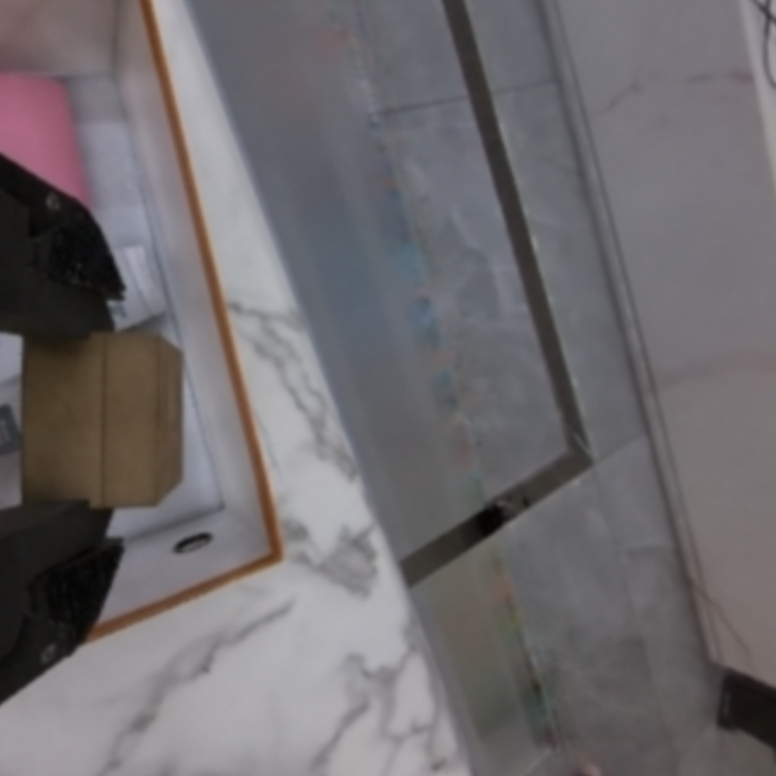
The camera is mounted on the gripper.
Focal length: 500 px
> how wide would u say the small brown box at (110,428) is
In cm, please. Roughly is fine. Leave out the unit.
6
> Checking: how far is the small brown box at (110,428) from my camera right now? In cm, please. Roughly is fine. Leave out the unit.
16
